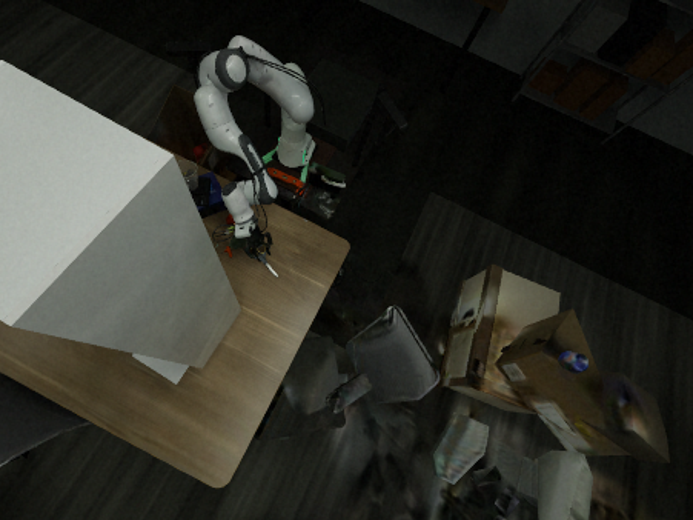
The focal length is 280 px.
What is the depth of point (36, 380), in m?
1.108
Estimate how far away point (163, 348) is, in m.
0.732
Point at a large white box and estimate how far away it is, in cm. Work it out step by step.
Location: (119, 219)
Edge pixels: (15, 327), (125, 127)
Size in the image = √((125 − 15)² + (327 − 127)²) = 228 px
True size ≈ 30.4 cm
Depth = focal length × true size / size in the image = 280 × 30.4 / 228 = 37.3 cm
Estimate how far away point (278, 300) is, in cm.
130.9
